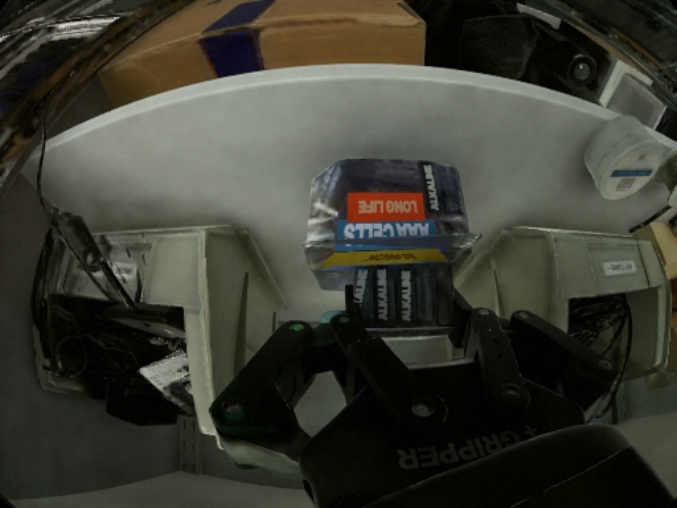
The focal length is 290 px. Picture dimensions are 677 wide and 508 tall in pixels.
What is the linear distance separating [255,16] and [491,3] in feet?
1.009

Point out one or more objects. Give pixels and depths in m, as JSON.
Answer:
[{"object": "power supplies", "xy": [171, 377], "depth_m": 0.176}, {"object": "battery pack", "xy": [401, 257], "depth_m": 0.122}, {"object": "black equipment", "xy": [577, 73], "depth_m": 0.270}]

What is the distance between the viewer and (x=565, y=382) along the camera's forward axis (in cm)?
7.1

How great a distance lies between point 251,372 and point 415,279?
0.092 m

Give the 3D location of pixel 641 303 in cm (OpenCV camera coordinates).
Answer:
(33.7, 5.5, 18.7)

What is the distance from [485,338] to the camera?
0.089 metres

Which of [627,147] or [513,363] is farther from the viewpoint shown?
[627,147]

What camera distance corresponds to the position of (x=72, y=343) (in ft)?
0.523

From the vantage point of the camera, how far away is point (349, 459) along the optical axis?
54 mm

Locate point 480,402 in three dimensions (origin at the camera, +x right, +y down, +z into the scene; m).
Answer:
(0.041, 0.043, 0.068)

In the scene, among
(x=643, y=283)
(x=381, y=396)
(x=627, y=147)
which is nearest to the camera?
(x=381, y=396)

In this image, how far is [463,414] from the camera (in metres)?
0.065

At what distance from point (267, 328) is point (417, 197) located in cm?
27.9

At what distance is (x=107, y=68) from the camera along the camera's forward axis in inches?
6.96

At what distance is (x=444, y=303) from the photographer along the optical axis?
13.3cm

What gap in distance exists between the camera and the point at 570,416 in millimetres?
54

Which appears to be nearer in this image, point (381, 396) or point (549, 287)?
point (381, 396)

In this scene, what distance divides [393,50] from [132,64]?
0.244 meters
